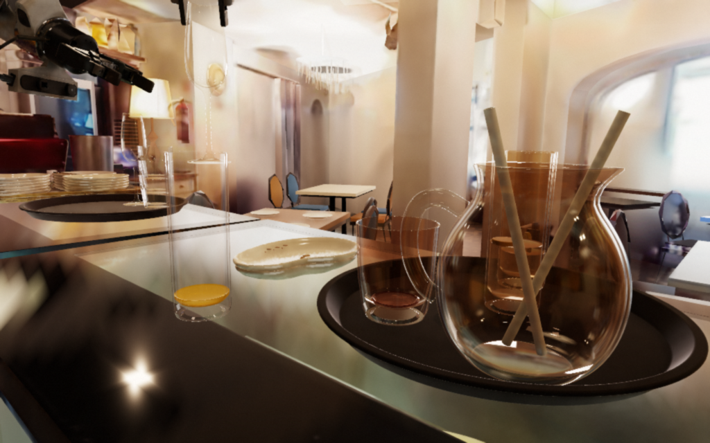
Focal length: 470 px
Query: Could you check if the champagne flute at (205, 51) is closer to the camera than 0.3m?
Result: Nope
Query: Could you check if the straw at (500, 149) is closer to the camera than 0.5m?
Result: Yep
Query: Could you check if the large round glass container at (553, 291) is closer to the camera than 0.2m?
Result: Nope
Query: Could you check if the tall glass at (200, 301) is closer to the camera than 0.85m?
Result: Yep
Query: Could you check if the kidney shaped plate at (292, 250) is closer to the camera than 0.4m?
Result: Nope
